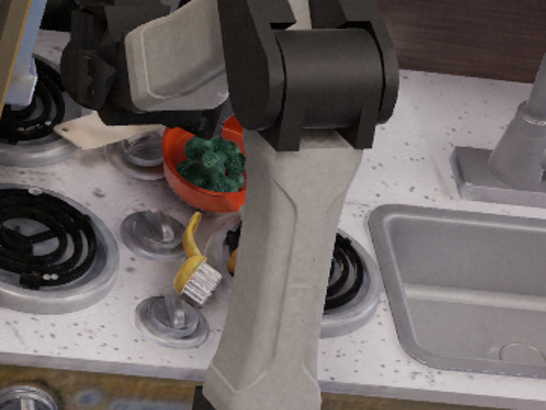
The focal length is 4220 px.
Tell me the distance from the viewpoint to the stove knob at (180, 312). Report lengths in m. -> 3.03
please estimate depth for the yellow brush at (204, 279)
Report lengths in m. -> 3.06
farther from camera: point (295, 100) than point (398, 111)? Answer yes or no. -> no
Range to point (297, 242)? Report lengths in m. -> 2.65
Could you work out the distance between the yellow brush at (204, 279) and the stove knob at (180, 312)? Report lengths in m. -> 0.04
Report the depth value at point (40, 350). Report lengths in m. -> 2.99
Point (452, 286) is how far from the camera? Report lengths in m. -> 3.26
